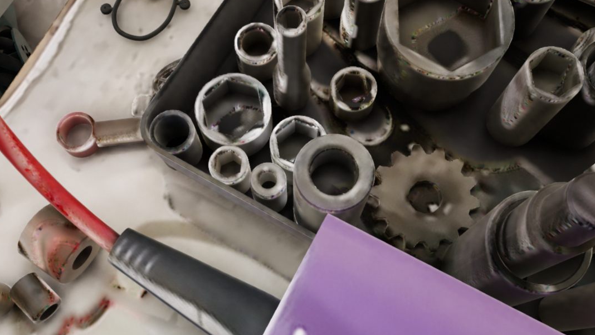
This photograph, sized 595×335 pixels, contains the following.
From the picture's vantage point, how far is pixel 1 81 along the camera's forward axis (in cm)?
113.4

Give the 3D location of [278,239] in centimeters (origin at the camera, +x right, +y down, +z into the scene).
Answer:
(-0.9, 3.4, 32.3)

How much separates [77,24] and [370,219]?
182mm

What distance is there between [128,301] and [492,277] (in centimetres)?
16.3

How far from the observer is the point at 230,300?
27.6 cm

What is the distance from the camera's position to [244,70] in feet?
1.095

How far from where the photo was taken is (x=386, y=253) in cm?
16.1

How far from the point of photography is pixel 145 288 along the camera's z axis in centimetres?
28.4

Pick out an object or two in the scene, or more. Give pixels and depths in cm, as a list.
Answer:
- stepped metal cylinder [552, 223]: 20.8 cm
- metal sprocket [456, 186]: 32.3 cm
- small grey socket [265, 194]: 29.2 cm
- grey box socket [517, 110]: 29.8 cm

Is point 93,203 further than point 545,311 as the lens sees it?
Yes

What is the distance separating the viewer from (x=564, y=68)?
0.953ft

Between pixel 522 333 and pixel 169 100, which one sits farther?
pixel 169 100

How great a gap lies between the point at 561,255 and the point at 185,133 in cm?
18.3

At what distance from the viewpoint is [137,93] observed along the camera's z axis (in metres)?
0.344

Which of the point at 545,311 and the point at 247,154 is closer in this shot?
the point at 545,311

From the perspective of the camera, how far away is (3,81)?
1135mm

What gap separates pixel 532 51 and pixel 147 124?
0.195m

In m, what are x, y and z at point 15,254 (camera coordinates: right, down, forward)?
(-0.133, 0.041, 0.321)
